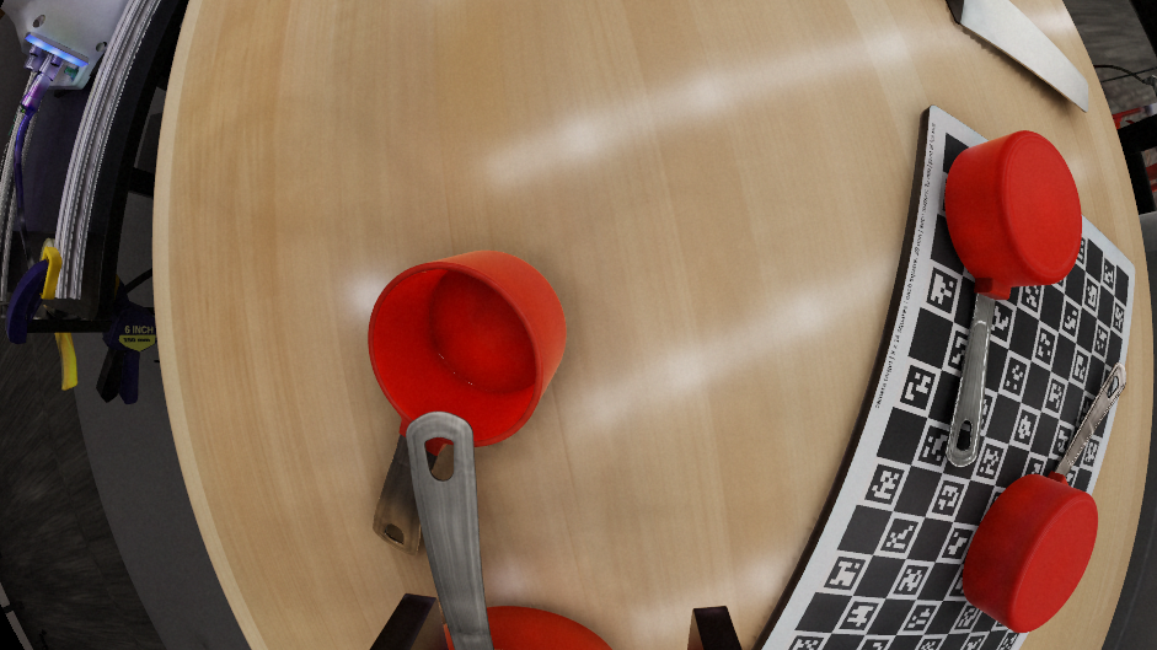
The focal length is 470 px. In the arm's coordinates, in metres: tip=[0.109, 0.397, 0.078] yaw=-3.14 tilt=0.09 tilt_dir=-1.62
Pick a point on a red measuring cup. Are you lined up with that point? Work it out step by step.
Red measuring cup: at (1030, 542)
Spot straight below the gripper: (581, 510)
Gap right in the image ≈ 0.180 m
Gap up in the image ≈ -0.023 m
Image right, in the arm's axes = (cos(yaw), sin(yaw)) = (cos(-3.14), sin(-3.14)) = (-1.000, -0.002)
Image up, in the arm's axes = (-sin(yaw), cos(yaw)) = (0.002, -1.000)
Move = gap right × image right + gap up × image up = 0.180 × (-1.000, -0.002) + (-0.023) × (0.002, -1.000) = (-0.180, 0.023) m
Target = tip + move = (0.109, 0.397) + (-0.180, 0.023) = (-0.071, 0.420) m
Distance to move = √((-0.180)² + 0.023²) = 0.181 m
Lined up (within 0.02 m)? 0.181 ≥ 0.02, so no
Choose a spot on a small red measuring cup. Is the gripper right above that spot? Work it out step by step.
Small red measuring cup: at (451, 344)
Spot straight below the gripper: (581, 510)
Gap right in the image ≈ -0.044 m
Gap up in the image ≈ 0.060 m
Image right, in the arm's axes = (cos(yaw), sin(yaw)) = (cos(-3.14), sin(-3.14)) = (-1.000, -0.002)
Image up, in the arm's axes = (-sin(yaw), cos(yaw)) = (0.002, -1.000)
Move = gap right × image right + gap up × image up = -0.044 × (-1.000, -0.002) + 0.060 × (0.002, -1.000) = (0.044, -0.060) m
Target = tip + move = (0.109, 0.397) + (0.044, -0.060) = (0.153, 0.337) m
Distance to move = √(0.044² + (-0.060)²) = 0.074 m
Lined up (within 0.02 m)? 0.074 ≥ 0.02, so no
